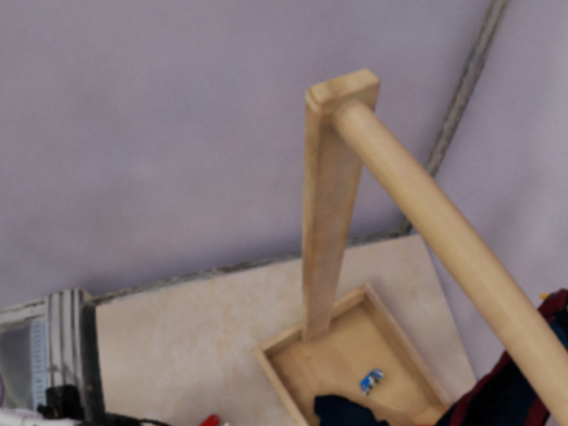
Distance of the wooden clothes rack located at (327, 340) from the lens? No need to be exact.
That's 73 cm.
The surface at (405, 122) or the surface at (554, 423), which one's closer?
That's the surface at (554, 423).
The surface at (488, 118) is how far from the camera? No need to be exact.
Its depth is about 55 cm.
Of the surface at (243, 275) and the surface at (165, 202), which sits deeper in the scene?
The surface at (243, 275), it's more distant.
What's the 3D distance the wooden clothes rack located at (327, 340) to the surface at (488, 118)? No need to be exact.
They're about 48 cm apart.
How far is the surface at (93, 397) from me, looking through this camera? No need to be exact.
That's 70 cm.
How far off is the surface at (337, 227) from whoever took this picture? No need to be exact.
It's about 40 cm away.
